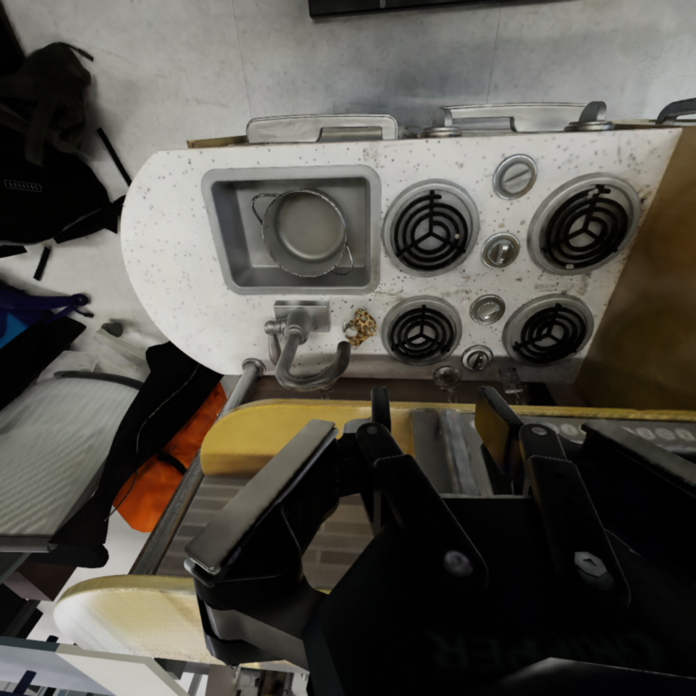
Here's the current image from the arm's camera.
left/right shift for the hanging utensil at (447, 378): 99 mm right.
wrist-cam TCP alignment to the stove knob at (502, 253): 155 mm right / 55 mm up.
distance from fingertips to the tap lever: 414 mm.
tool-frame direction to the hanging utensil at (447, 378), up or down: Down.
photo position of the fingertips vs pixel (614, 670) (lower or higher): Higher.
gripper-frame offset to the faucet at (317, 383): 91 mm left / 92 mm down / 223 mm forward.
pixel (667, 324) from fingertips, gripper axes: 333 mm right / 24 mm down / 272 mm forward.
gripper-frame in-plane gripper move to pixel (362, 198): 43 mm left / 135 mm up.
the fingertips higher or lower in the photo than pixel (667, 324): Lower.
